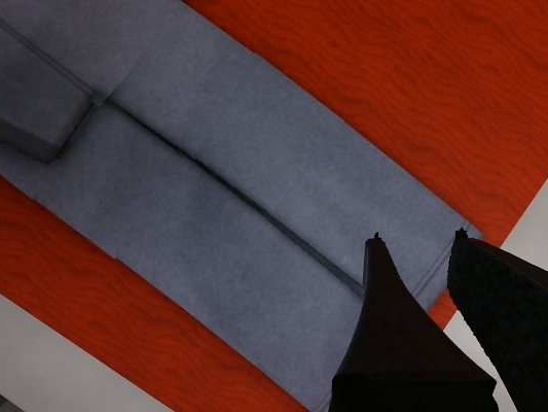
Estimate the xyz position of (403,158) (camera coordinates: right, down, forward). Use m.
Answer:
(0.098, -0.036, 0.235)

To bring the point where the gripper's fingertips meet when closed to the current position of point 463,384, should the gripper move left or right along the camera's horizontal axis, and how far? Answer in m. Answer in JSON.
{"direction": "left", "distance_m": 0.025}

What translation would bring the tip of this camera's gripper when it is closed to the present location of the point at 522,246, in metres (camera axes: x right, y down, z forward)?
(0.202, 0.022, 0.198)

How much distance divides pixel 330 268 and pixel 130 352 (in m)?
0.157

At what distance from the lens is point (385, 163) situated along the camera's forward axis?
0.226m

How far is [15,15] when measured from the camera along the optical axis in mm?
217

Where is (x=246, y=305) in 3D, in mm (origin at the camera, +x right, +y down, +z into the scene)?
(-19, 70, 225)

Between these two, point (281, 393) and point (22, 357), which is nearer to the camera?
point (281, 393)

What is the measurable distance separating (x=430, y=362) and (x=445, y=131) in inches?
8.96

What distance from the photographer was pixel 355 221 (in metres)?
0.225

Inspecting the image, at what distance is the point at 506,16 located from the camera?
235mm

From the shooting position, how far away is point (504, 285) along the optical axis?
0.085 meters

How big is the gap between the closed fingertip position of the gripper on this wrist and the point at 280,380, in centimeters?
16.1

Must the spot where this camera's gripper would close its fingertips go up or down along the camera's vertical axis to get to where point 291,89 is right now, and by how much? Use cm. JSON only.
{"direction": "up", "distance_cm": 10.2}

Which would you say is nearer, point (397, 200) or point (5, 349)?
point (397, 200)

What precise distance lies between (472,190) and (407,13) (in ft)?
0.464

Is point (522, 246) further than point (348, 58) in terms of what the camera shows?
Yes

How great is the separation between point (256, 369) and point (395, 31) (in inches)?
10.69

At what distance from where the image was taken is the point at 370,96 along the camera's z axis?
0.235m

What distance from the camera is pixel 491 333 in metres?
0.092

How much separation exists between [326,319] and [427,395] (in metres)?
0.191

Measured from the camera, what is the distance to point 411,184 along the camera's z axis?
226mm

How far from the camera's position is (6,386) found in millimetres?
310

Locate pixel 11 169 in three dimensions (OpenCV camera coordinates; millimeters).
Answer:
(-179, -25, 224)
